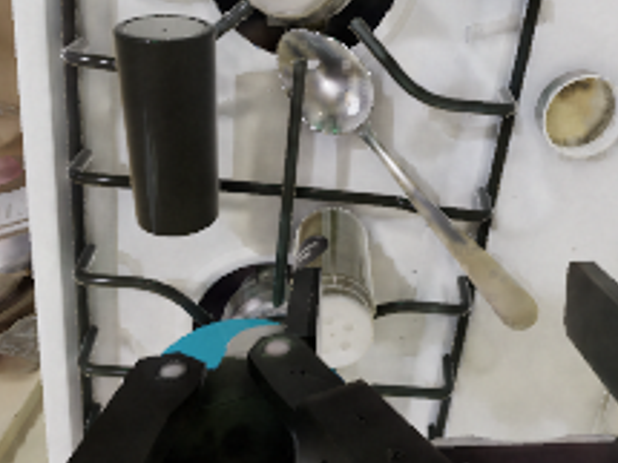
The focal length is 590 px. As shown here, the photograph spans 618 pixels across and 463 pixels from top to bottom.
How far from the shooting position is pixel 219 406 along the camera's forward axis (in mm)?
112

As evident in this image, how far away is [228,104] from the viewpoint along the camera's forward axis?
32.4 cm

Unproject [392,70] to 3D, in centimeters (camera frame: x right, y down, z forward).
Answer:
(4.1, -7.7, 25.8)

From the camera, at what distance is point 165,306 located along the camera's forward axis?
391mm

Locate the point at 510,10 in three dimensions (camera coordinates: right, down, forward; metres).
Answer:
(0.105, -0.116, 0.277)

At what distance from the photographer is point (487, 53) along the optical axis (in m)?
0.29

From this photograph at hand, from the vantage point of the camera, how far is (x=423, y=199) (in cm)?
29.1

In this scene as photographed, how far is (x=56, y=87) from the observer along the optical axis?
0.30 metres

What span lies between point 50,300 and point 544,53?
0.999ft

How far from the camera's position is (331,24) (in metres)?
0.35

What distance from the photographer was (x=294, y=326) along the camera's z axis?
5.13 inches

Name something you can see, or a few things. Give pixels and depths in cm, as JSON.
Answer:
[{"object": "black cylinder", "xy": [176, 67], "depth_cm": 22.4}, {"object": "shaker jar", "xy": [343, 263], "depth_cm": 29.9}, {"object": "metal spoon", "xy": [334, 93], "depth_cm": 30.9}]
